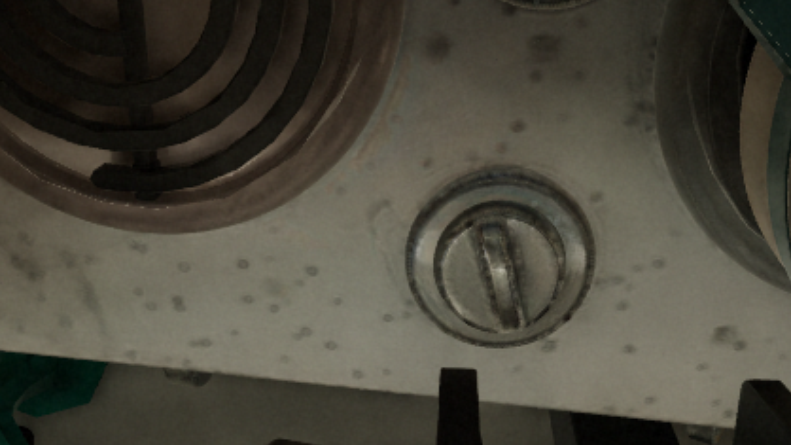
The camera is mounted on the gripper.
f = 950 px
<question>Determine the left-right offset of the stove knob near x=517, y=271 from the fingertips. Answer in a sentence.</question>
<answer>It comes to 0.8 centimetres to the left.</answer>
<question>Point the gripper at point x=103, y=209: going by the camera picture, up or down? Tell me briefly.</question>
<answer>Up, in its own frame.</answer>
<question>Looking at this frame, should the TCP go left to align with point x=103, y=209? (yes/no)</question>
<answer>Yes.</answer>
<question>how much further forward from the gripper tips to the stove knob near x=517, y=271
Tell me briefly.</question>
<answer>Approximately 9.4 centimetres.</answer>
